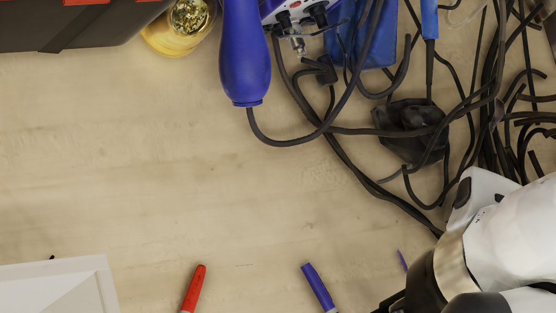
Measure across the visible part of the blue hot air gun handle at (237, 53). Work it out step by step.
Actual span ~ 4.7 cm
Edges: (218, 53), (269, 53)
Span in pixels = 269 - 218 = 51 px
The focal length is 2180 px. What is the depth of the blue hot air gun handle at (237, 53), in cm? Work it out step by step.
Depth = focal length * actual span / span in pixels = 2180 * 4.7 / 51 = 200.9 cm
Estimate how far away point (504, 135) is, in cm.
221.7
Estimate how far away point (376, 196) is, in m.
2.093
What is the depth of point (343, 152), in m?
2.097
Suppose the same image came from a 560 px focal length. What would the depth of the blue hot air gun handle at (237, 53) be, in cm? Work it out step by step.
Depth = focal length * actual span / span in pixels = 560 * 4.7 / 51 = 51.6 cm
